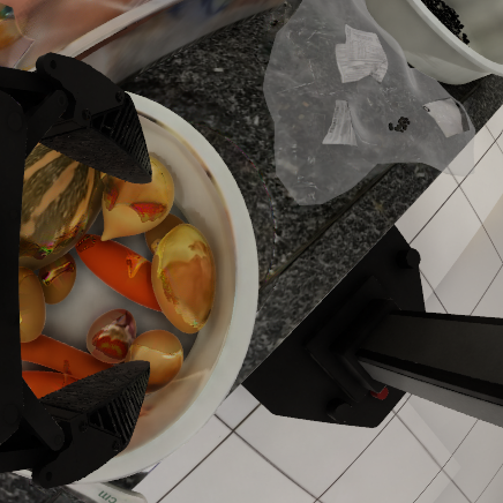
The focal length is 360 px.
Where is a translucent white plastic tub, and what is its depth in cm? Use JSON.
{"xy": [162, 37], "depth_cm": 24.1}
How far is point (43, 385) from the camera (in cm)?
22.2
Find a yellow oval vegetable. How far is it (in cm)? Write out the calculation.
Location: (190, 263)
Edge pixels: (183, 224), (183, 332)
Size in the image = 332 − 224 = 108 px
Real size ≈ 7.5 cm
Distance from the camera = focal length × real size / size in the image = 360 × 7.5 / 108 = 25.0 cm
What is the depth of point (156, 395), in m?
0.260
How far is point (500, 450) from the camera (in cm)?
154.6
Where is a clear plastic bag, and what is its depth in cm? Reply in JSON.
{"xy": [338, 74], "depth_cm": 31.8}
